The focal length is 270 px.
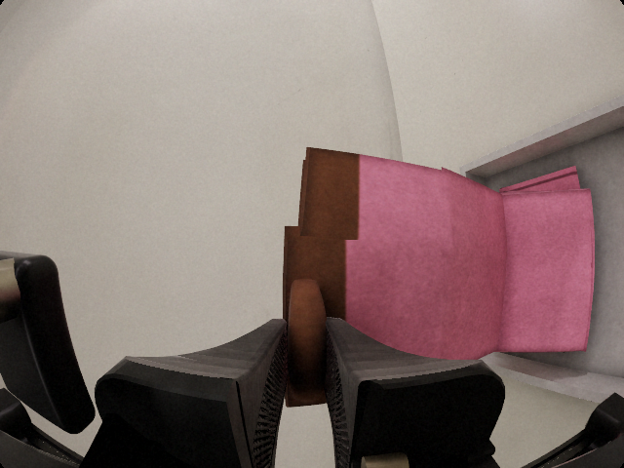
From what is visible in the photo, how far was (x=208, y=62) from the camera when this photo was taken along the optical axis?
37.1cm

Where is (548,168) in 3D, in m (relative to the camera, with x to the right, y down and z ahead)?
(0.214, -0.060, 0.169)

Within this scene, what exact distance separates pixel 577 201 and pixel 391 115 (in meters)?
0.382

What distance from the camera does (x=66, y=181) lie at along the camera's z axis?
11.21 inches

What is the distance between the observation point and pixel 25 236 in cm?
25.0

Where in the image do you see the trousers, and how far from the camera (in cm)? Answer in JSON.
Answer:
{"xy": [431, 248], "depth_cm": 11.6}

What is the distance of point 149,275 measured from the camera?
309 mm

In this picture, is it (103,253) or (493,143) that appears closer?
(493,143)

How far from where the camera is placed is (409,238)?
0.375 ft

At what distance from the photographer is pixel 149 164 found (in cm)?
32.7

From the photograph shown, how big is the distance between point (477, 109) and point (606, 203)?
0.631ft

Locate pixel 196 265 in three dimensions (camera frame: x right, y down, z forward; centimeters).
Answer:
(-15.3, 4.2, 32.9)

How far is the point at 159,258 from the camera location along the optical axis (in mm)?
316

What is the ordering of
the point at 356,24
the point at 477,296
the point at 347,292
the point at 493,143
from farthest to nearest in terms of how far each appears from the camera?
the point at 356,24 > the point at 493,143 > the point at 477,296 > the point at 347,292

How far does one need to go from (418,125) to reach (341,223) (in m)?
0.353

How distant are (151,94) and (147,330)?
1.191 feet

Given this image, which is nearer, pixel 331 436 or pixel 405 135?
pixel 331 436

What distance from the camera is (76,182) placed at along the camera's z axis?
290 mm
